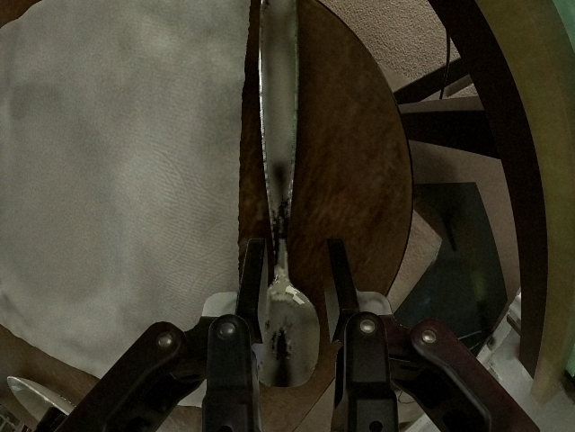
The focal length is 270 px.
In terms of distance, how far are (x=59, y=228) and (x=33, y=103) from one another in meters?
0.08

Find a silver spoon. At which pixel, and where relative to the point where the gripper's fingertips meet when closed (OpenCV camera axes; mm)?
(300, 352), offset (4, 59, 22)

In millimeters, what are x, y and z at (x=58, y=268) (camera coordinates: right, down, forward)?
(-156, 36, 133)

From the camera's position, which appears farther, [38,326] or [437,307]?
[437,307]

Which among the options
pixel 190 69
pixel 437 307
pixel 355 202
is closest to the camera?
pixel 190 69

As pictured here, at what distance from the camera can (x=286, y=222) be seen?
0.355 feet

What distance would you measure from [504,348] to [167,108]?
6.040 feet

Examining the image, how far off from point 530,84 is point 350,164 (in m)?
0.10

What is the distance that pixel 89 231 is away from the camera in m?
0.12

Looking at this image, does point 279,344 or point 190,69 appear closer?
point 190,69

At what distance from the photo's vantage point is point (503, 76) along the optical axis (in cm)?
10.5

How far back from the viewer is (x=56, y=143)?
107mm

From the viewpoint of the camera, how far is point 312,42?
9.7cm

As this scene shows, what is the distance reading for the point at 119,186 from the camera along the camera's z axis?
11.2cm

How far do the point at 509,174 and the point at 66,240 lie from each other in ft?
1.01

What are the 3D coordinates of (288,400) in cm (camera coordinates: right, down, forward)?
(0.1, 13.8, 16.8)

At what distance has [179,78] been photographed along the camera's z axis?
0.10 metres

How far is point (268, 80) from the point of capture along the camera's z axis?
0.10 meters
